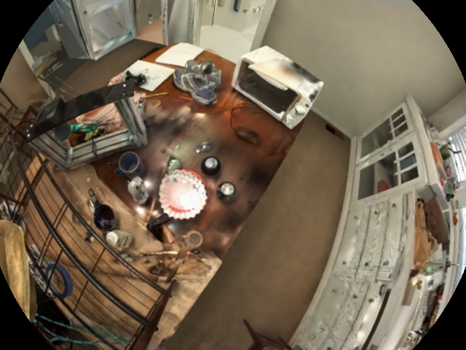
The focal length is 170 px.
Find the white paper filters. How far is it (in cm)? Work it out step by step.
Pixel: (178, 193)
Opposite edges: (158, 192), (207, 198)
Size in pixels = √((207 − 158)² + (198 − 192)²) = 49 px
Physical size ≈ 15.1 cm
Depth = focal length × physical size ÷ size in pixels = 170 × 15.1 ÷ 49 = 52.4 cm
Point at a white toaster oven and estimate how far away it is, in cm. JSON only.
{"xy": [258, 92], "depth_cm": 69.1}
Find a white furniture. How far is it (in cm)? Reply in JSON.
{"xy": [376, 228], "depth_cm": 99.6}
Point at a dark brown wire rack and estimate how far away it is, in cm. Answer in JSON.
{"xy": [149, 322], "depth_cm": 17.0}
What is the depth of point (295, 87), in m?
0.563
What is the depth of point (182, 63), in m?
0.786
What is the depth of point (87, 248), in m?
0.423
